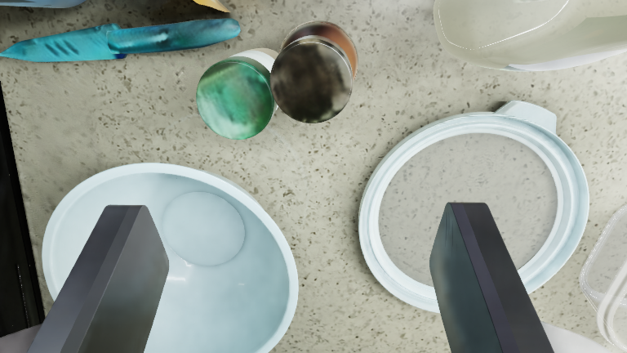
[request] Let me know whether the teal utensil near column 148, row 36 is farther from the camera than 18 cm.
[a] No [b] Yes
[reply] [b] Yes
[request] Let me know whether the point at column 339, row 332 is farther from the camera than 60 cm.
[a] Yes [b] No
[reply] [b] No
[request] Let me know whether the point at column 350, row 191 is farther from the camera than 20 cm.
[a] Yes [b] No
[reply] [a] Yes
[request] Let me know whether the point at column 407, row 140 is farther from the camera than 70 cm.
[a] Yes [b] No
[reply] [b] No
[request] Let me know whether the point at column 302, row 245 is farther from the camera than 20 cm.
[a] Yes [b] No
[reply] [a] Yes
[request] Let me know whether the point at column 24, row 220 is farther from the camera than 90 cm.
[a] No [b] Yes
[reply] [a] No
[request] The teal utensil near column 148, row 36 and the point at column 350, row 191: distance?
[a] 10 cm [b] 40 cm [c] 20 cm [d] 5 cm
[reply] [c] 20 cm
